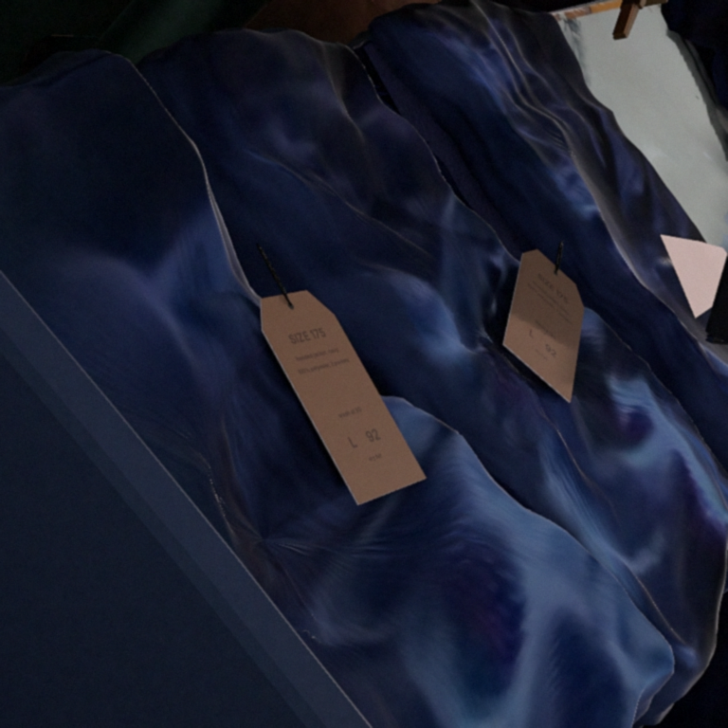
Prompt: Need depth of pixel (114,413) from the camera. I need it in centimetres. Format: JSON
Response: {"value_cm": 40.9}

Prompt: Of pixel (55,207) and pixel (682,223), which has the smaller depth? Format: JSON
Response: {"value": "pixel (55,207)"}

Prompt: In terms of distance from the camera, by what margin does pixel (718,483) exceed pixel (225,702)? I need it in centimetres. Format: JSON
Response: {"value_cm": 59.5}

Prompt: Along the viewing direction, how far away is pixel (20,129)? I need it in centimetres. Format: JSON
Response: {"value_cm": 68.7}

Prompt: Give the 3D distance separating pixel (718,483) and pixel (225,702). I need it in centimetres. Format: JSON
Response: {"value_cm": 66.1}

